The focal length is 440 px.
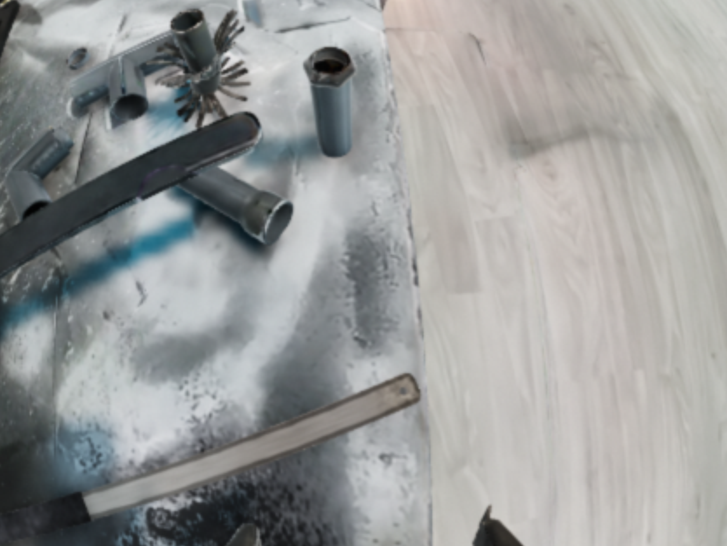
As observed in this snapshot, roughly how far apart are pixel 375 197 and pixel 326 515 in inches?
7.24

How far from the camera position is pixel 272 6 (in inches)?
12.28

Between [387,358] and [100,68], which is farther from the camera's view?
[100,68]

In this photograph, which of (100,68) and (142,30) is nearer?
(100,68)

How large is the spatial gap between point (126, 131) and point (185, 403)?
0.199 m

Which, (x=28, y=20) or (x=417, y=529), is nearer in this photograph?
(x=417, y=529)

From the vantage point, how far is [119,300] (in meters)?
0.238

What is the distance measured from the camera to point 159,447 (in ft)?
0.702

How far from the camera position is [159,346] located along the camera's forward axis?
0.231 metres

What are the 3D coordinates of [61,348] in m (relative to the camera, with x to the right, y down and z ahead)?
(-0.191, 0.044, 0.228)

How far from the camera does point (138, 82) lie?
261mm

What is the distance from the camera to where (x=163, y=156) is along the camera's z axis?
17.0 cm

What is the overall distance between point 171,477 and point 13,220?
0.745 feet

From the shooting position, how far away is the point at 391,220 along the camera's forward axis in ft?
0.842

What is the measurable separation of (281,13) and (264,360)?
272 mm

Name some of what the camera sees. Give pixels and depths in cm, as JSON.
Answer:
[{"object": "grey hacksaw blade", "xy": [335, 414], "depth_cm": 22.2}, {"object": "fringed grey pipe", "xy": [203, 58], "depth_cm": 23.3}, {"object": "long flat black bar", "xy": [18, 246], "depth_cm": 15.7}]

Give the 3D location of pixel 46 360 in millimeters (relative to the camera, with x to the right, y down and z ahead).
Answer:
(-204, 52, 225)

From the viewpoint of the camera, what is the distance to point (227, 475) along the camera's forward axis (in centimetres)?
20.9
